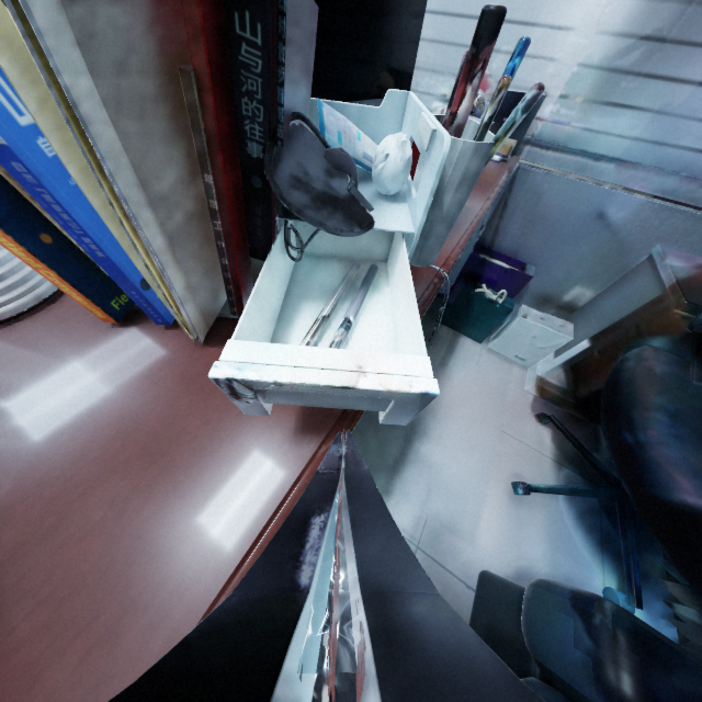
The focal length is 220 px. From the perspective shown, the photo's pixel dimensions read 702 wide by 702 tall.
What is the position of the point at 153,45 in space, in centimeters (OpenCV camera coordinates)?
(-10.3, -15.9, 11.3)

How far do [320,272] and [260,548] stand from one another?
248mm

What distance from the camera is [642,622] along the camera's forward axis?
15.80 inches

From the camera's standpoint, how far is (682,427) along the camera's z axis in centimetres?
58.4

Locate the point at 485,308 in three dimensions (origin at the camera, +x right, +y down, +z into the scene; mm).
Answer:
(721, -227, 1167)

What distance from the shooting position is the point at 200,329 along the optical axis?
9.48 inches

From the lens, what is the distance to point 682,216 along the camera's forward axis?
789 mm

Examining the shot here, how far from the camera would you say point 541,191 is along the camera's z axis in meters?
0.934

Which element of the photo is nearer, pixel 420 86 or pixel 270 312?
pixel 270 312

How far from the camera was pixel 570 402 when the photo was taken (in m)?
1.055

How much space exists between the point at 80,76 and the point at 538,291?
1592mm

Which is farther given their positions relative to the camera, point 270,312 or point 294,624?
point 270,312

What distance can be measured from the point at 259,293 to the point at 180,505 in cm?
17.7

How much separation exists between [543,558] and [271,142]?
1314 millimetres

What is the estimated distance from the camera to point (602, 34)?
65.8 centimetres

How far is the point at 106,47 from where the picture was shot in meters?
0.094

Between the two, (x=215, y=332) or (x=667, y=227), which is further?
(x=667, y=227)
